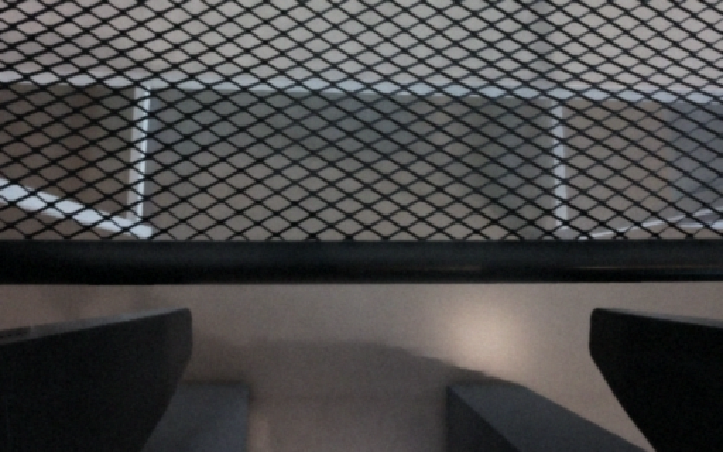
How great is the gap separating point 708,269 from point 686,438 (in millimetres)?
27

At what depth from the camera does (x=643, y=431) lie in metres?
0.089

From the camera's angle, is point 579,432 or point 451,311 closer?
point 579,432

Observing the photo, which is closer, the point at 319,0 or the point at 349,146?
the point at 319,0

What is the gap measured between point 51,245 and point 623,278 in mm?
92

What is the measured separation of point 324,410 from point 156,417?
34.14 inches

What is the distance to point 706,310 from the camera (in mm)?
955

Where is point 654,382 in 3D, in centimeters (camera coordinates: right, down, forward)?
(5.1, 2.7, 8.6)

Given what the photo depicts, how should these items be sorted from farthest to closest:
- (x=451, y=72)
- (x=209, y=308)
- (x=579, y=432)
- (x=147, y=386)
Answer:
1. (x=209, y=308)
2. (x=579, y=432)
3. (x=451, y=72)
4. (x=147, y=386)

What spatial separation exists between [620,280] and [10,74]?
0.219 metres

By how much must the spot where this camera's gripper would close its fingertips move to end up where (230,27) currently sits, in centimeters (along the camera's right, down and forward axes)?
(-5.7, -10.0, 8.4)

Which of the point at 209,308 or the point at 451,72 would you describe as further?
the point at 209,308

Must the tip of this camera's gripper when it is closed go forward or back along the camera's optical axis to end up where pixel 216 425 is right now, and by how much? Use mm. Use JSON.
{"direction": "forward", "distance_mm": 566}

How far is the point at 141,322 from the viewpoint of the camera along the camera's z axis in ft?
0.282

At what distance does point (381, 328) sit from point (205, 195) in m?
0.415

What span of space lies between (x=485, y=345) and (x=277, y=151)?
91.2cm

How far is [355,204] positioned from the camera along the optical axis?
0.955 m

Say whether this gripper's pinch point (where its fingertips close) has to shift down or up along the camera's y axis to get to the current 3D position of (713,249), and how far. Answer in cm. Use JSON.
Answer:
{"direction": "up", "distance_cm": 2.0}

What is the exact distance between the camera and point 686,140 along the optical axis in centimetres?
58.6

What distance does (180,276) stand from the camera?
0.078m

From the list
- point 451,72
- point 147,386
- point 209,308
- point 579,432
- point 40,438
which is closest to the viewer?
point 40,438

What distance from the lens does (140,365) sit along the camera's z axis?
0.281ft

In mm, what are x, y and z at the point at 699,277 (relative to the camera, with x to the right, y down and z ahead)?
(56, 9, 83)

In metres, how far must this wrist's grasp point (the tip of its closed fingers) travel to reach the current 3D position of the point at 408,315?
0.839

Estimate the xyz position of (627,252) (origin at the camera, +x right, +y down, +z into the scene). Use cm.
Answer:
(4.3, 0.4, 8.2)

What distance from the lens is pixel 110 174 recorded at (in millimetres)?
82

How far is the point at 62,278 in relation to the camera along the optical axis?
3.06 inches
